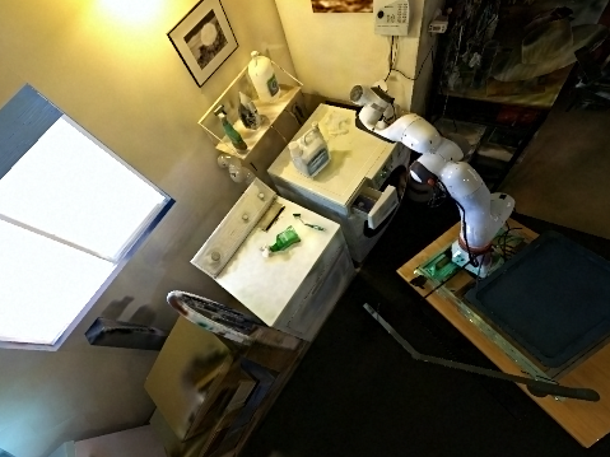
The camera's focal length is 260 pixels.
What's the depth of the gallon jug @ (268, 77) in this frame? I need it in cm. 162 cm.
From the camera's point of view, which is nearer: the detergent drawer @ (382, 205) or the dark blue tote @ (553, 321)? The dark blue tote.
How far is the white appliance @ (305, 317) from where the picture was taken? I need it in cm. 181 cm.
The large white detergent jug @ (315, 150) closer than the surface at (513, 280)? Reply YES or NO. NO.
What's nearer the camera in this picture, the surface at (301, 220) or the surface at (224, 211)? The surface at (301, 220).
